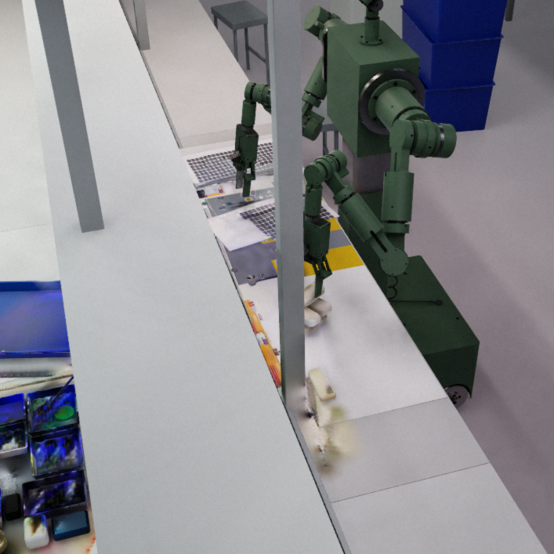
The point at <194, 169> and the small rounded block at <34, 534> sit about 157 centimeters from each other.
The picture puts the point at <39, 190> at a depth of 300 centimeters.
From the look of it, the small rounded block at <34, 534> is 180 centimeters from the camera.
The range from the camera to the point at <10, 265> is 264 centimeters.
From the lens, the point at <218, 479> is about 117 centimeters away.
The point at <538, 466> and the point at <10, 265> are 186 centimeters apart.
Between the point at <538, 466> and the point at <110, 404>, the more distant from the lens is the point at <538, 466>.
